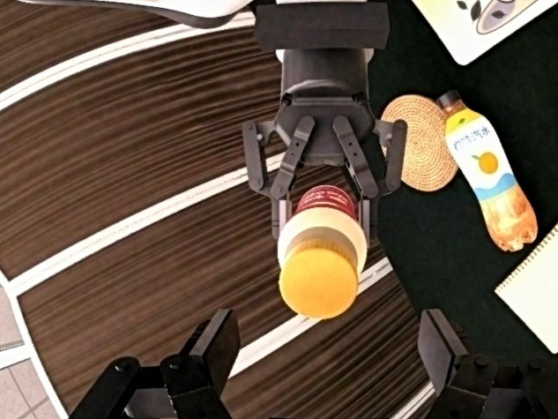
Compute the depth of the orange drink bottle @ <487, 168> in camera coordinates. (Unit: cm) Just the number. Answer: 30.1
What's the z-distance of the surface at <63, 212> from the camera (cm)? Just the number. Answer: 85.1
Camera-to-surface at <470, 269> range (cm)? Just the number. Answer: 44.3
